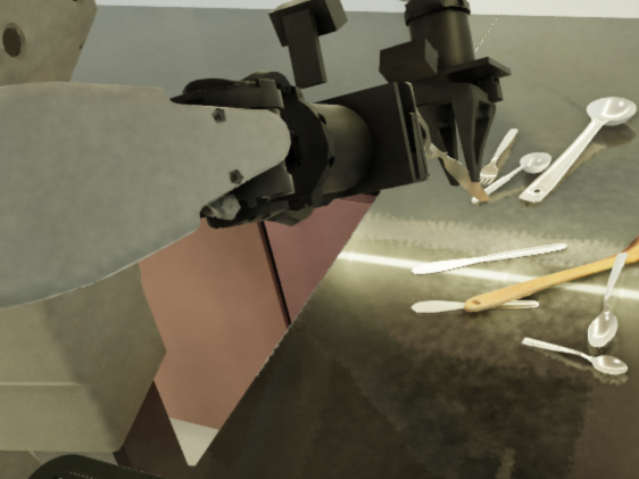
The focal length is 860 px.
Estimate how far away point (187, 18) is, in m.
1.88
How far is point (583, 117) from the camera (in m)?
1.29
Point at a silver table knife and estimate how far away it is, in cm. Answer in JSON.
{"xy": [529, 252], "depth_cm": 103.9}
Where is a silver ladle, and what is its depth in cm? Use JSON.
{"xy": [610, 116], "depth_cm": 127.6}
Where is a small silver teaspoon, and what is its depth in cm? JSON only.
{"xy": [607, 361], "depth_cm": 87.5}
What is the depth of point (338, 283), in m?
1.04
